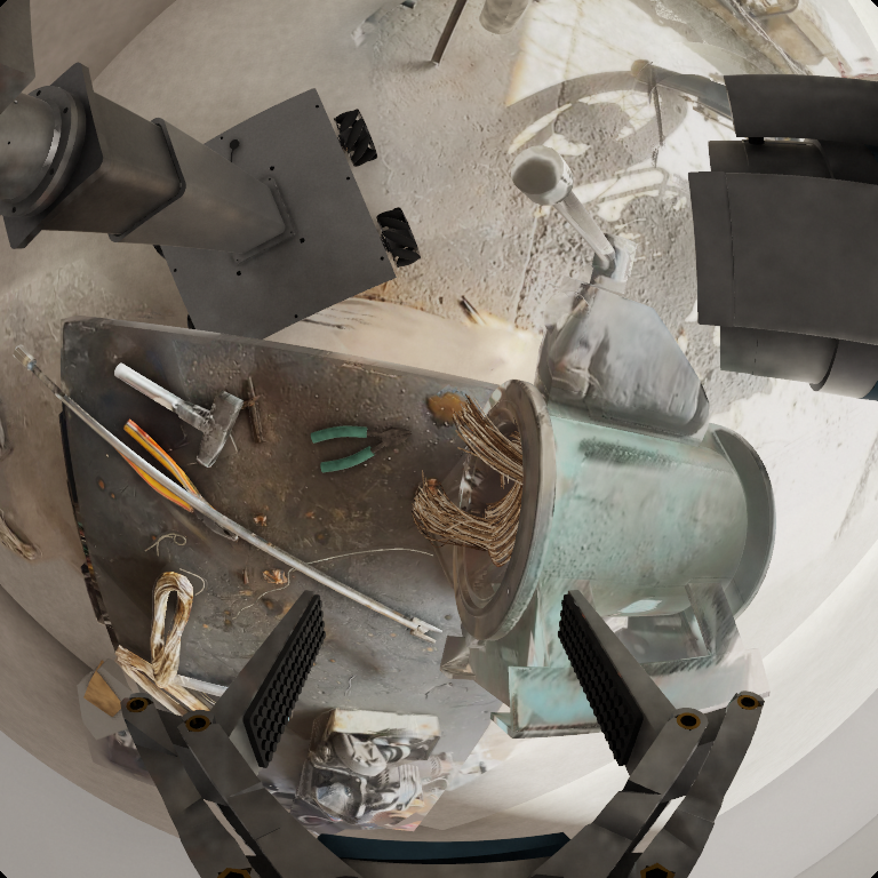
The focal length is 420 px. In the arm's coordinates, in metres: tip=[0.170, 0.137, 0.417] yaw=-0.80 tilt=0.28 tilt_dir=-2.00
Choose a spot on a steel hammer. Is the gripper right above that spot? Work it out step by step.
Steel hammer: pixel (215, 422)
Where the gripper would land: (409, 388)
Offset right in the picture ~ -0.234 m
Offset up in the picture ~ -0.023 m
Picture right, in the arm's axes = (cos(yaw), sin(yaw)) = (cos(-0.80), sin(-0.80)) = (0.697, -0.717)
Picture up, in the arm's axes = (-sin(yaw), cos(yaw)) = (0.717, 0.697)
Move = offset right * picture right + offset up * picture up = -0.234 * (0.697, -0.717) + (-0.023) * (0.717, 0.697) = (-0.180, 0.152) m
Goal = tip + move = (0.170, 0.137) + (-0.180, 0.152) = (-0.010, 0.289) m
Distance to move = sqrt((-0.180)**2 + 0.152**2) = 0.236 m
Lined up (within 0.02 m)? 0.236 >= 0.02, so no
